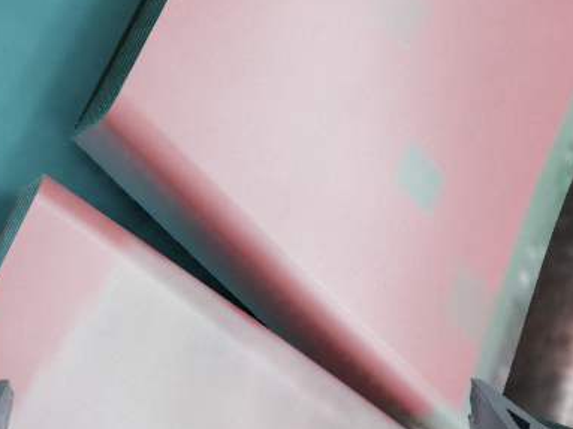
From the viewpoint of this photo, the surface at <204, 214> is twenty-four centimetres away.
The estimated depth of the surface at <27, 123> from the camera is twenty-nine centimetres.
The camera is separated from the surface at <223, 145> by twenty-four centimetres.
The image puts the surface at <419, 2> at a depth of twenty-six centimetres.
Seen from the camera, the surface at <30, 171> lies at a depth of twenty-nine centimetres.
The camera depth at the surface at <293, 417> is twenty-four centimetres.
